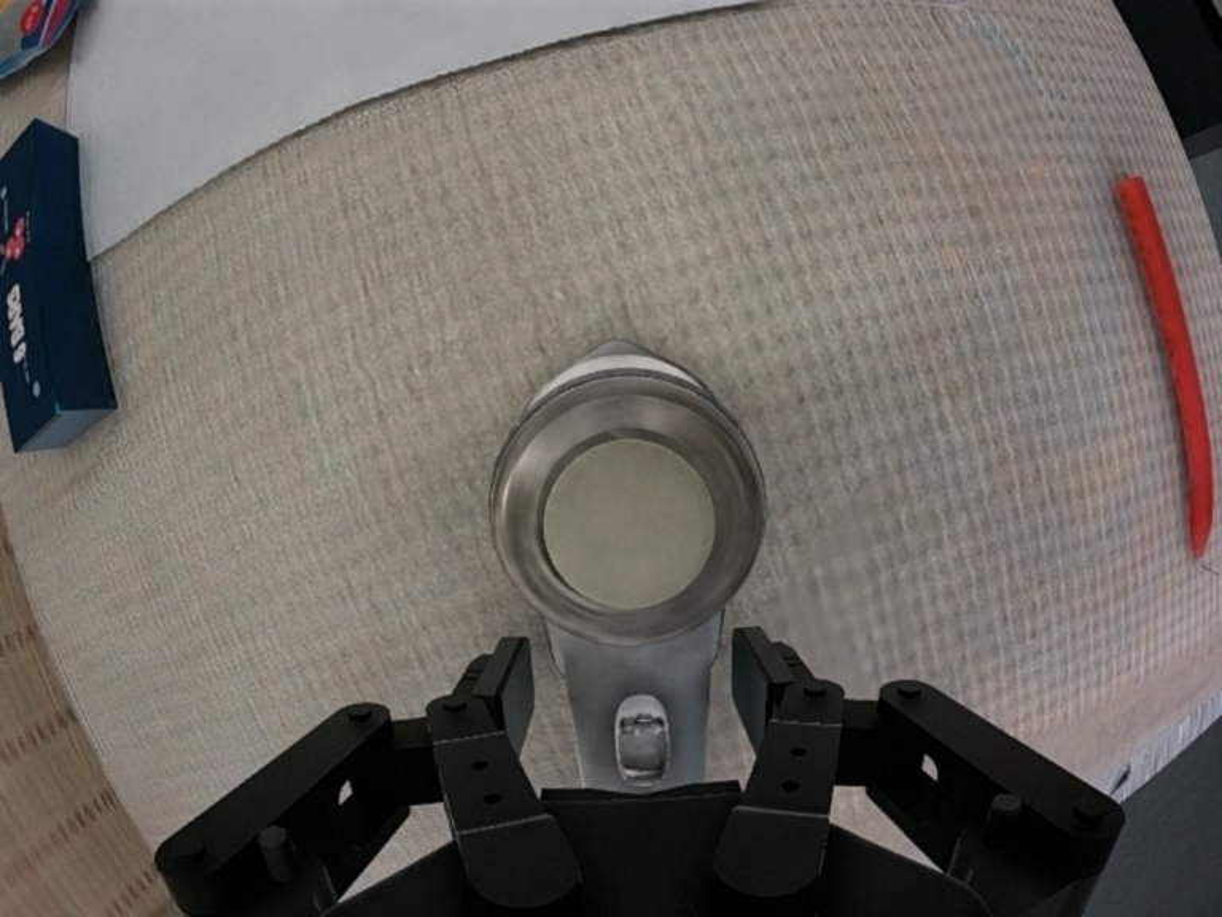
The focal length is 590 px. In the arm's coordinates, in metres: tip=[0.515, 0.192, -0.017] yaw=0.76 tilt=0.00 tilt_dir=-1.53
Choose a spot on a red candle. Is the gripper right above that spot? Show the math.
Red candle: at (1189, 392)
Spot straight below the gripper: (629, 601)
Gap right in the image ≈ 0.276 m
Gap up in the image ≈ 0.073 m
Image right, in the arm's axes = (cos(yaw), sin(yaw)) = (cos(0.76), sin(0.76)) = (0.725, 0.689)
Image up, in the arm's axes = (-sin(yaw), cos(yaw)) = (-0.689, 0.725)
Move = gap right × image right + gap up × image up = 0.276 × (0.725, 0.689) + 0.073 × (-0.689, 0.725) = (0.150, 0.243) m
New position = tip + move = (0.515, 0.192) + (0.150, 0.243) = (0.665, 0.435) m
Length of the move = √(0.150² + 0.243²) = 0.286 m
Lined up (within 0.02 m)? 0.286 ≥ 0.02, so no
